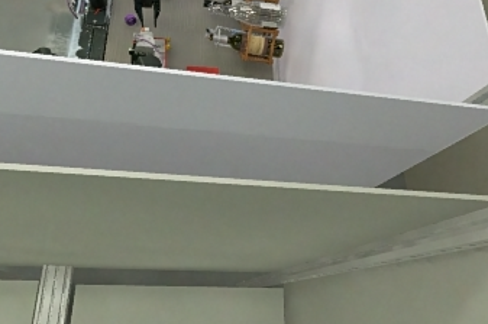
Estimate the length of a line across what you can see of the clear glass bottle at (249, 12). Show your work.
Real size ~ 29.3 cm
Endpoints: (208, 8), (286, 17)
Apparent size = sqrt((286 - 208)**2 + (17 - 8)**2) = 79 px
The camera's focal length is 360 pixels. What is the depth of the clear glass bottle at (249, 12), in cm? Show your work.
Depth = focal length * real size / apparent size = 360 * 29.3 / 79 = 133.5 cm
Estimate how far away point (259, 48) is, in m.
1.392
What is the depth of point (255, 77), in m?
1.546
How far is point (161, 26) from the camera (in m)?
1.545
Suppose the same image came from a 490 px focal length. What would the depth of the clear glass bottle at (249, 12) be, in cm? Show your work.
Depth = focal length * real size / apparent size = 490 * 29.3 / 79 = 181.7 cm
